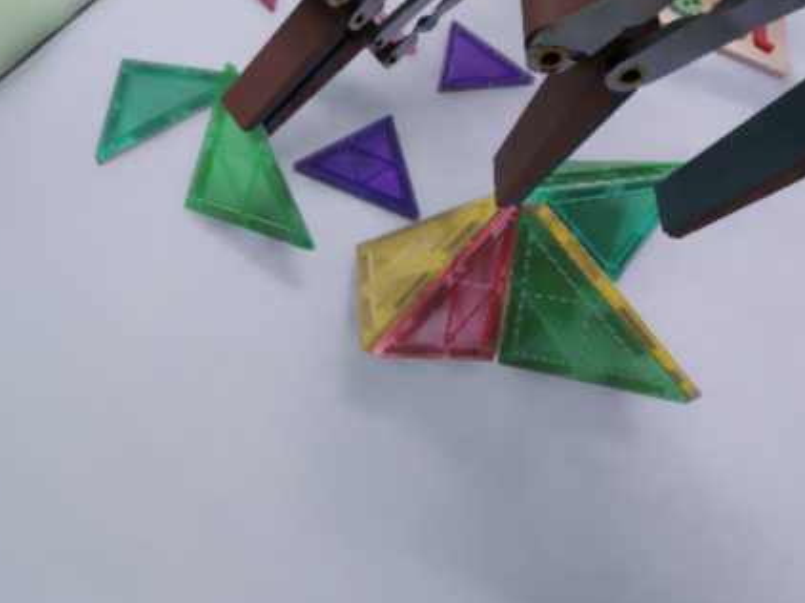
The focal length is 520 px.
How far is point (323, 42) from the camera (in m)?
0.214
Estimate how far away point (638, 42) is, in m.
0.106
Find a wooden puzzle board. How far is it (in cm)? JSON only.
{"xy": [746, 56], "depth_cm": 40.6}
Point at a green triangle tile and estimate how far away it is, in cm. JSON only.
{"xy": [577, 315], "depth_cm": 21.9}
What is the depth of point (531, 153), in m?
0.150
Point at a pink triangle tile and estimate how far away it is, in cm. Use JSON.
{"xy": [479, 289], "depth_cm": 22.0}
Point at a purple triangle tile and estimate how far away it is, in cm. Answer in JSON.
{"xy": [472, 58], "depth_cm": 34.3}
